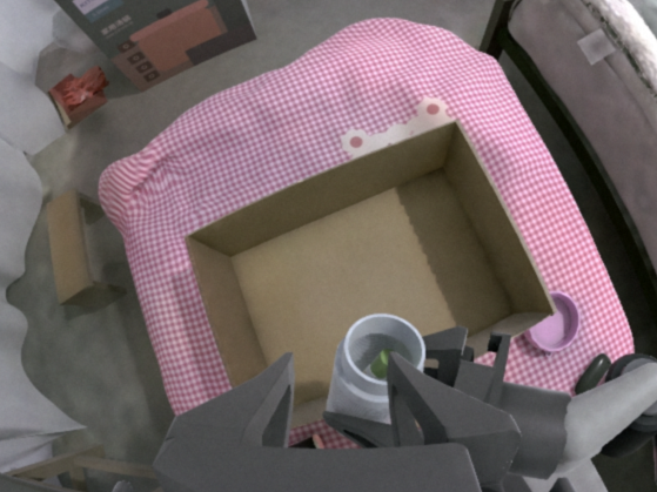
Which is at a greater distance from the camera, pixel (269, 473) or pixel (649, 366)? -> Pixel (649, 366).
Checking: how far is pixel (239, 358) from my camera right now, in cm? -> 35.3cm.
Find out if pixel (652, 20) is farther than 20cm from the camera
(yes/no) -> Yes.
